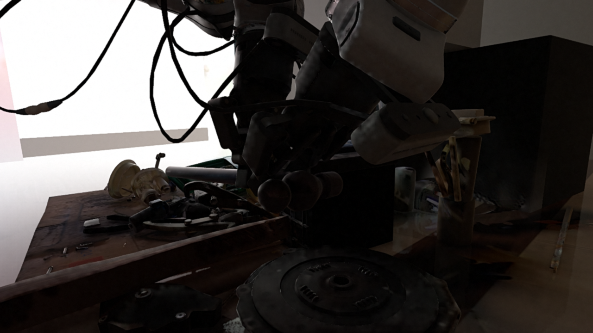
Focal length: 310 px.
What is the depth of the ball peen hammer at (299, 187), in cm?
32.5
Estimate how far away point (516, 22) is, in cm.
160.0
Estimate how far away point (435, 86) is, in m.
0.187
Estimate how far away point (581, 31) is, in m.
1.442
